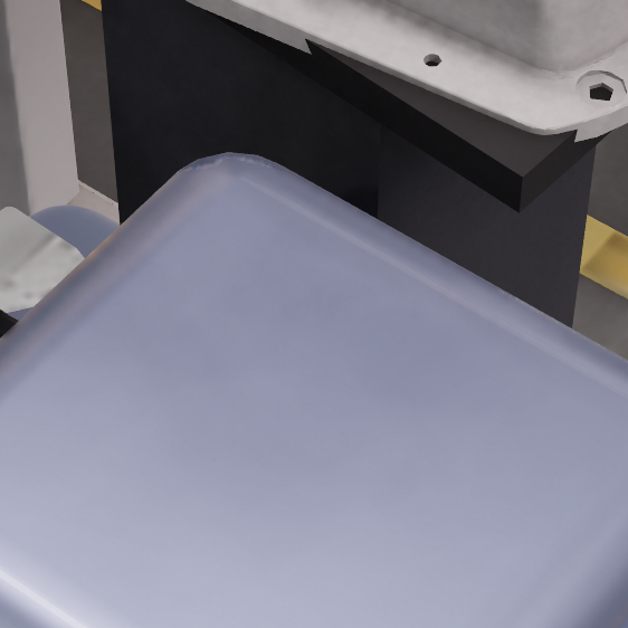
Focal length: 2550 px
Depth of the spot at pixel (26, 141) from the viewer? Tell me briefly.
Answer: 1705 millimeters or so.
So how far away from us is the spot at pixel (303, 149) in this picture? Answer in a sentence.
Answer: The camera is 934 millimeters from the spot at pixel (303, 149).
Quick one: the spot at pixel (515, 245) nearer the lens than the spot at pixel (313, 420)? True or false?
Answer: false
